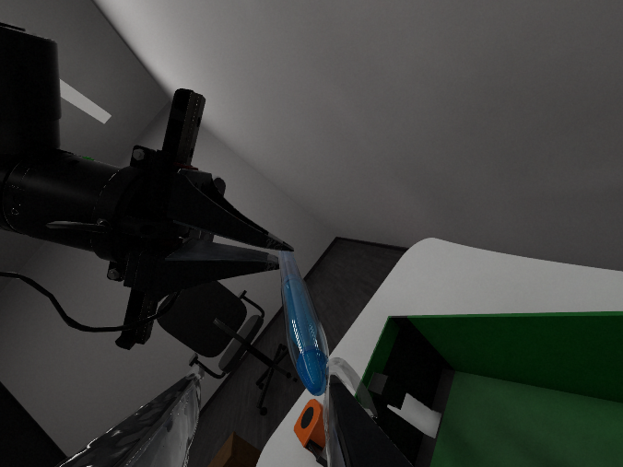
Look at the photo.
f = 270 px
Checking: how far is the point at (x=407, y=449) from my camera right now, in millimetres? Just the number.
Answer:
233
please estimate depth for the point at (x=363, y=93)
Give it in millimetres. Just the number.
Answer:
782
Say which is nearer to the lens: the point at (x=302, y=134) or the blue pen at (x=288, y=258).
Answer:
blue pen at (x=288, y=258)
